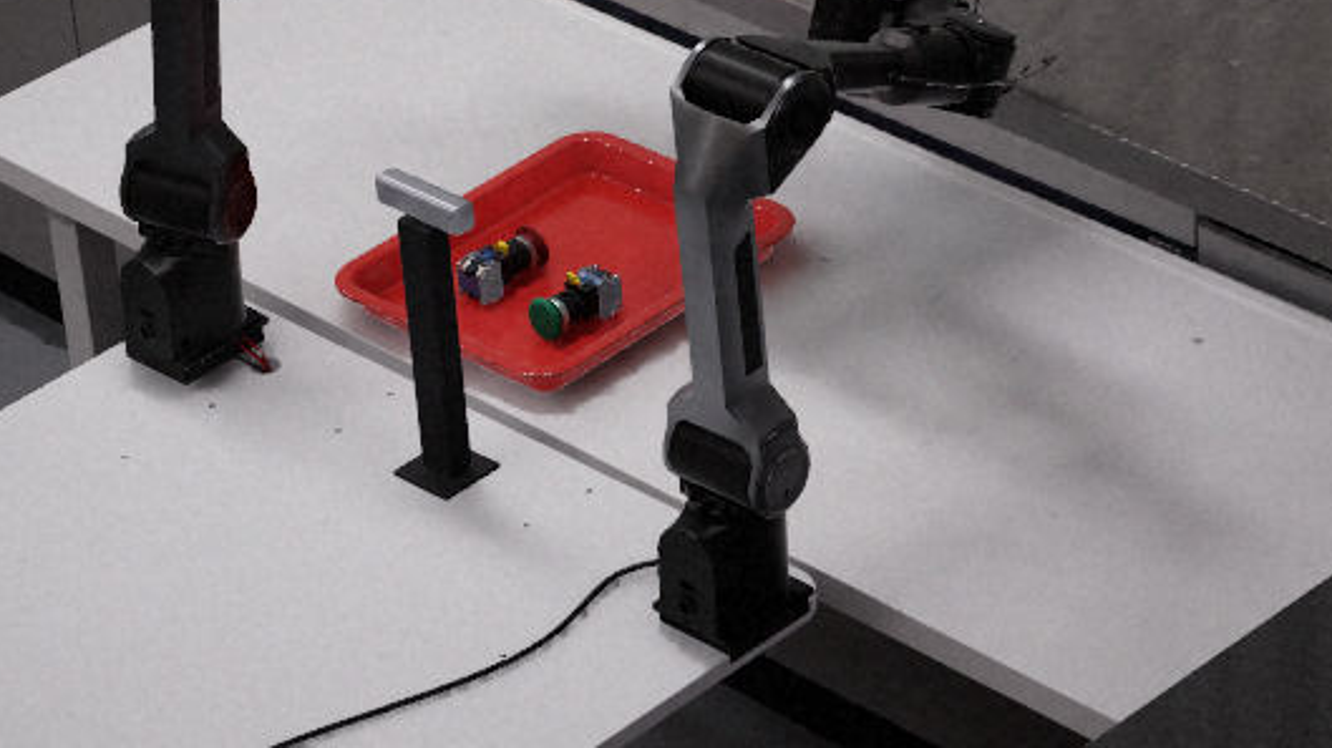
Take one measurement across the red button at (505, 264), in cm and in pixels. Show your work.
True size ~ 8.3 cm
Opposite edges: (458, 287), (548, 244)
Size in the image = sqrt((548 - 458)**2 + (287 - 244)**2) = 100 px
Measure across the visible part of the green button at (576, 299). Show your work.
True size ~ 8.3 cm
Opposite edges: (529, 320), (621, 280)
Size in the image = sqrt((621 - 529)**2 + (320 - 280)**2) = 100 px
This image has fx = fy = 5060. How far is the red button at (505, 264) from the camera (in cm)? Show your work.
Depth = focal length * true size / size in the image = 5060 * 8.3 / 100 = 420.0 cm
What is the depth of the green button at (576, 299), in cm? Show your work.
Depth = focal length * true size / size in the image = 5060 * 8.3 / 100 = 420.0 cm
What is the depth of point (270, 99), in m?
4.418
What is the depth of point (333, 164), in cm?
431.4
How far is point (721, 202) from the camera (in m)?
3.510
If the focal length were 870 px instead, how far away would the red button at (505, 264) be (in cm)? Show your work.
Depth = focal length * true size / size in the image = 870 * 8.3 / 100 = 72.2 cm
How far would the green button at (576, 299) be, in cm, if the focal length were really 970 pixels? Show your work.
Depth = focal length * true size / size in the image = 970 * 8.3 / 100 = 80.5 cm
